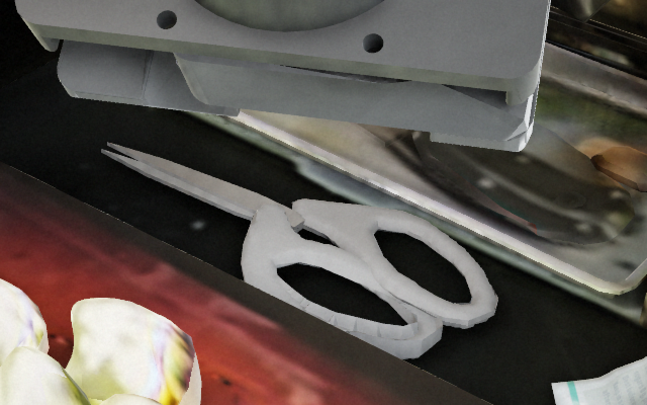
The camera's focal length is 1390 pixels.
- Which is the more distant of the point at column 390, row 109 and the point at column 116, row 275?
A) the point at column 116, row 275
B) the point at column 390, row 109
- A
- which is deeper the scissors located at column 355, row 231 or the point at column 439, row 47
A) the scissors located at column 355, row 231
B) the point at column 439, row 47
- A
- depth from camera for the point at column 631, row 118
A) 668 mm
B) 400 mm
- A
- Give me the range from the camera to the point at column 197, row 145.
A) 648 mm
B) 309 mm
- A
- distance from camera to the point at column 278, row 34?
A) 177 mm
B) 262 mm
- B
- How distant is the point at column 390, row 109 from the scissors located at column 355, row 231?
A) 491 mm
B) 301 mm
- B
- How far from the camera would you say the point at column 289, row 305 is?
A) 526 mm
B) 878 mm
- A
